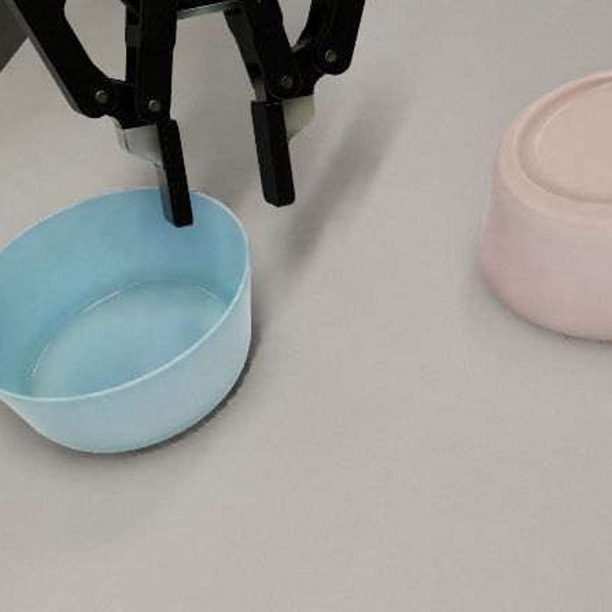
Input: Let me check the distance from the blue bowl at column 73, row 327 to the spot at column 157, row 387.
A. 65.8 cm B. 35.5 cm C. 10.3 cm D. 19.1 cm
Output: C
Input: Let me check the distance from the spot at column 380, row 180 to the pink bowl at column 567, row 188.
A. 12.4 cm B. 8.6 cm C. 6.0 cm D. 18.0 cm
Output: A
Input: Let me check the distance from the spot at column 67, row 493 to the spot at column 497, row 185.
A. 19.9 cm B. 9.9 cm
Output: A
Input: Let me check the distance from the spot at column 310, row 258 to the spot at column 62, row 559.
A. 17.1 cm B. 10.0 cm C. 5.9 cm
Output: A
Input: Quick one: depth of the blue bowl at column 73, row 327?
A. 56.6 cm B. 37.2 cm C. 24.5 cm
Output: A
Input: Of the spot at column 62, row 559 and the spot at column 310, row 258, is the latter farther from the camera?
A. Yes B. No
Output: A
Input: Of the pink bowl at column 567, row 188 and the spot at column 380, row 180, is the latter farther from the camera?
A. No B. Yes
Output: B
